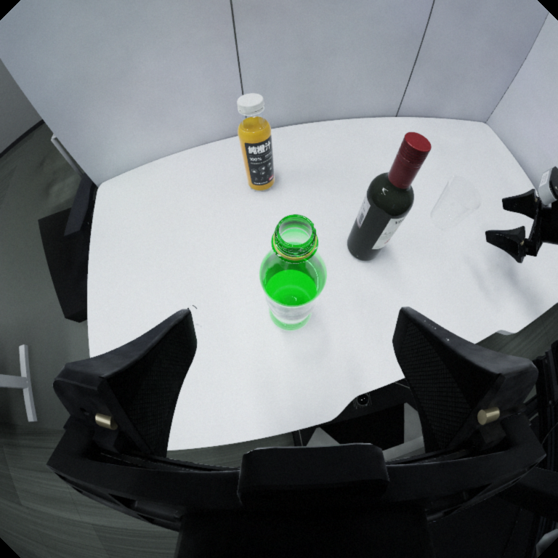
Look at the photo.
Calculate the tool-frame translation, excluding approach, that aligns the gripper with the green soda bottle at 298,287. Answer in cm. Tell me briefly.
You'd move 0.6 cm to the right and 2.3 cm down.
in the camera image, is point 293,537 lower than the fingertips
Yes.
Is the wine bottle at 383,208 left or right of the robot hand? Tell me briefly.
Right, I think.
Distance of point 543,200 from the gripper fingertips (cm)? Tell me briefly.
37.2 cm in a straight line.
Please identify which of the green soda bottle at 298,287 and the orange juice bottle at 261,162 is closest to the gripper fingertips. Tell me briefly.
The green soda bottle is the nearer one.
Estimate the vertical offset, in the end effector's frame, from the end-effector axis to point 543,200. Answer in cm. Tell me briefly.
You'd move 8.0 cm up.
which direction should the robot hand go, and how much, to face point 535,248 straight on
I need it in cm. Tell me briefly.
Adjust 34.5 cm to the right and 1.1 cm up.
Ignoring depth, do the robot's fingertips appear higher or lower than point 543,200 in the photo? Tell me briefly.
The robot's fingertips are lower in the photo.
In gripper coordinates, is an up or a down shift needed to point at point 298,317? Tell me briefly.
Go down.
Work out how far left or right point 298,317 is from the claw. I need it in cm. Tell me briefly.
1.0 cm to the right.
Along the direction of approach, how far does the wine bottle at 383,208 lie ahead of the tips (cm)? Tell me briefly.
Approx. 19.4 cm.
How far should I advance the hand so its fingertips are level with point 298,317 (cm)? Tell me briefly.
Point 298,317: 13.7 cm.
